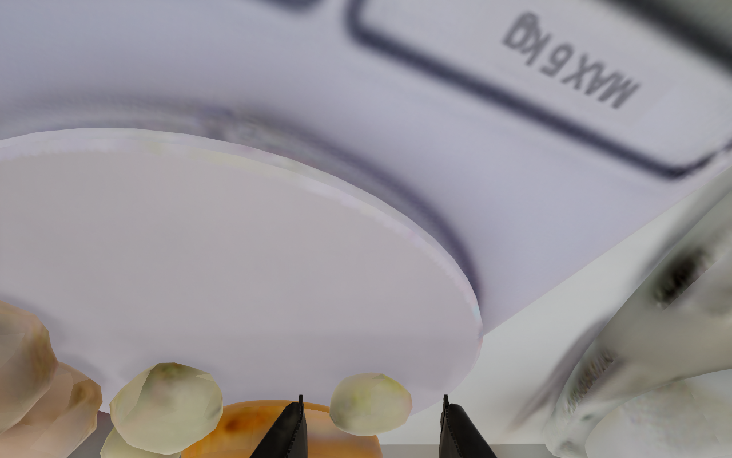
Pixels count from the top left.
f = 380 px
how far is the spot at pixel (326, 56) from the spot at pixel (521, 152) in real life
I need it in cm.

Approximately 3.4 centimetres

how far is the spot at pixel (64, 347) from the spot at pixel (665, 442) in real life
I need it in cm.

Approximately 17.2 centimetres

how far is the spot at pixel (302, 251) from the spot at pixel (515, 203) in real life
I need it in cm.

Approximately 4.0 centimetres

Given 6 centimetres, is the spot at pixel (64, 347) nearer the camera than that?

No

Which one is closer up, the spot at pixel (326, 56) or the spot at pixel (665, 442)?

The spot at pixel (326, 56)

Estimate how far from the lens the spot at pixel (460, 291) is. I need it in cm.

Approximately 7.1 centimetres

